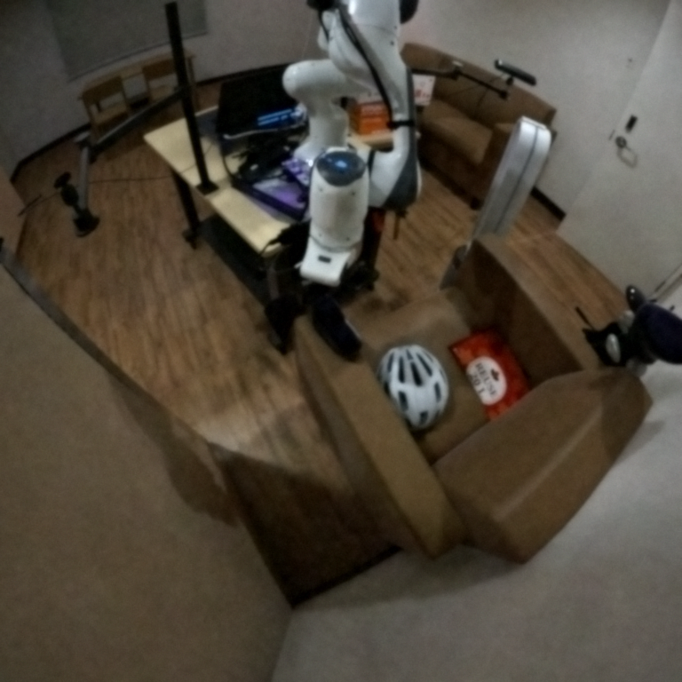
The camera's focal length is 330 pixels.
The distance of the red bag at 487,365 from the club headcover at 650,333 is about 59.0 cm.
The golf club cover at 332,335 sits 70.0 cm from the camera.
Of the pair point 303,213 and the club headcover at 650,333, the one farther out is point 303,213.
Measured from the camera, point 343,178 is 40.8 cm away.
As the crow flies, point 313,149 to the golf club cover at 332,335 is 57.7 cm.
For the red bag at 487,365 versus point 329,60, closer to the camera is point 329,60.
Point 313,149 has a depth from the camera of 86.7 cm.
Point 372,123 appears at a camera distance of 174.5 cm.
